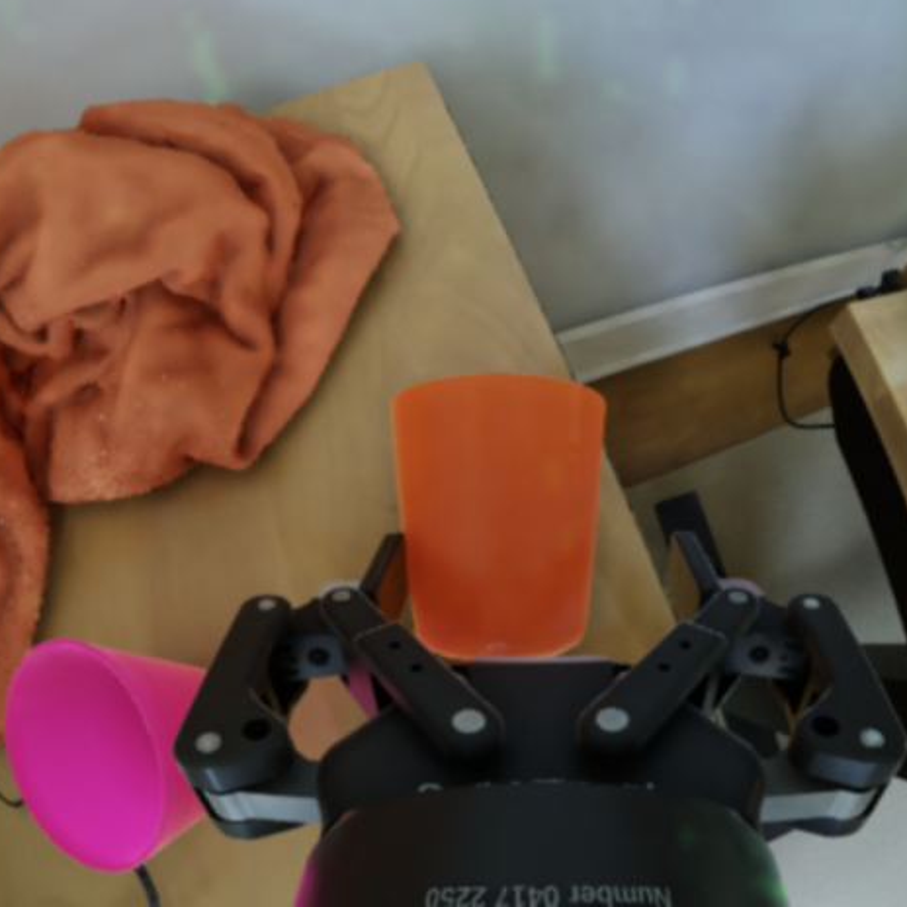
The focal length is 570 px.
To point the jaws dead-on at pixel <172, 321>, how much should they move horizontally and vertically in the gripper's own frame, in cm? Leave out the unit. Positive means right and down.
-16.2, -7.7
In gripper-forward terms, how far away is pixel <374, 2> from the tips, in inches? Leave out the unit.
8.9
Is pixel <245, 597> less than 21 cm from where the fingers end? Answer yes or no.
Yes
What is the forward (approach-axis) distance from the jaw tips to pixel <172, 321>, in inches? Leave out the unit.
1.7
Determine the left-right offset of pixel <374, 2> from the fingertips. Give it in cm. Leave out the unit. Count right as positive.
-11.9
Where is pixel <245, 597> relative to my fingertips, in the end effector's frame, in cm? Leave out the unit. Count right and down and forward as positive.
-12.6, 3.8, 1.0
